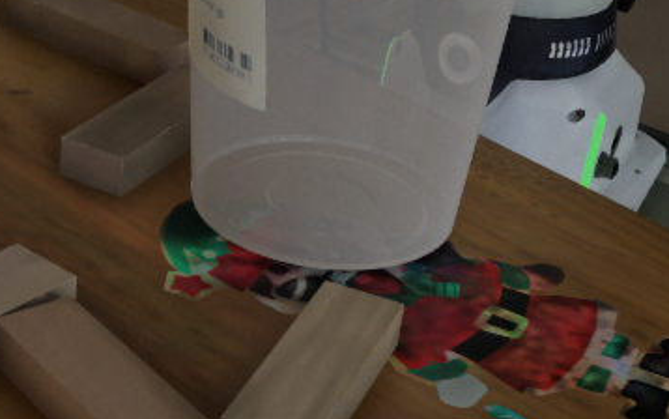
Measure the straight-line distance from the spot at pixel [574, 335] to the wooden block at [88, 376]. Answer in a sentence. I get 15.3 cm.
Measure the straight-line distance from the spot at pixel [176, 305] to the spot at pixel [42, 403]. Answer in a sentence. I get 6.6 cm.
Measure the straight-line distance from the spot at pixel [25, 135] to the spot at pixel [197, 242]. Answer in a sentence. I get 8.7 cm.
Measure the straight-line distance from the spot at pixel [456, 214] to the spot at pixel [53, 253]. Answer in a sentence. I get 13.7 cm.
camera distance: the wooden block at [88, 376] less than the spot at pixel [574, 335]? Yes.
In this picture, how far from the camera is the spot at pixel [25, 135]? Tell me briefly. Around 55.3 cm.
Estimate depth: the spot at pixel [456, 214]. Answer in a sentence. I'd say 54.3 cm.
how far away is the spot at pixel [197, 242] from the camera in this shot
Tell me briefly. Approximately 50.6 cm.
